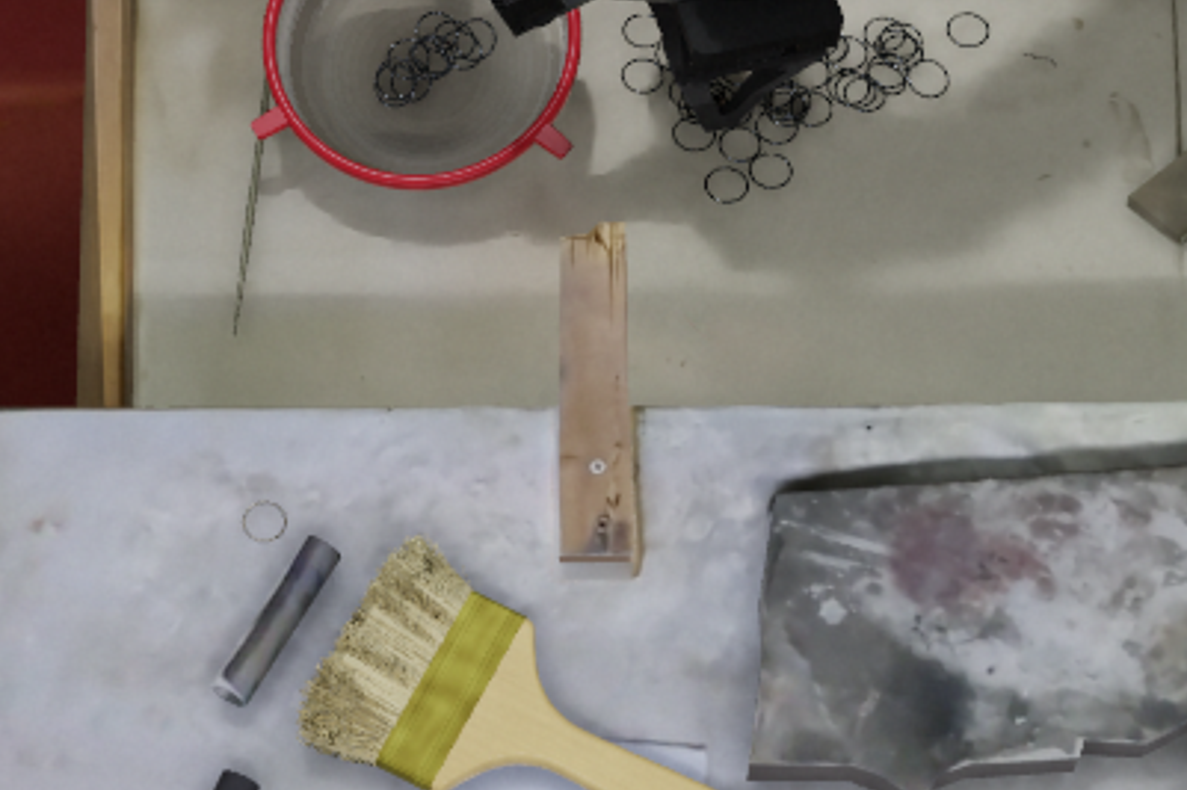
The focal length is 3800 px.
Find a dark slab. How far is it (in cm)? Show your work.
Pixel: (907, 699)
Edge pixels: (1032, 476), (1052, 771)
Span in pixels = sqrt((1052 - 1032)^2 + (771 - 476)^2) = 296 px
True span ≈ 11.6 cm
Depth = focal length * true span / span in pixels = 3800 * 11.6 / 296 = 148.9 cm
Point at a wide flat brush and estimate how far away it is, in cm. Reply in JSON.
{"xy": [407, 690], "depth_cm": 142.0}
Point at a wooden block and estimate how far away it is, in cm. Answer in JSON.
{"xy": [599, 294], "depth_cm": 148.1}
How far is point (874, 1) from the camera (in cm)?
169.1
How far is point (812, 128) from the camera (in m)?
1.657
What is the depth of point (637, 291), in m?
1.615
